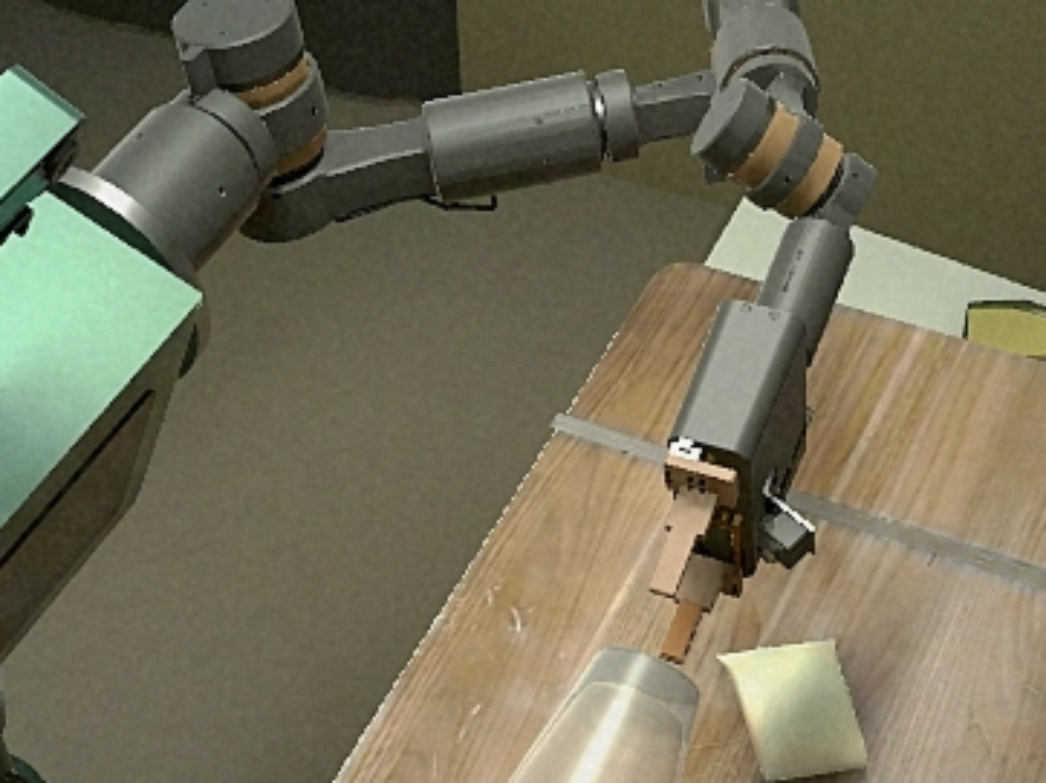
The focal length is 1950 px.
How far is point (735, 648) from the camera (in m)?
1.35
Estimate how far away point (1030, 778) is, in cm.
127.8
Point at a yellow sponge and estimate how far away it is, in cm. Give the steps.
Location: (813, 723)
Opposite edges: (747, 725), (849, 694)
Apparent size = √((849 - 747)² + (725 - 694)²) = 107 px
True size ≈ 7.3 cm
Distance from the camera = focal length × true size / apparent size = 1950 × 7.3 / 107 = 133.0 cm
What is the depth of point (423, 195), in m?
1.41
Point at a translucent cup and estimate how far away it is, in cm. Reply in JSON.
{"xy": [622, 694], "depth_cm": 98.1}
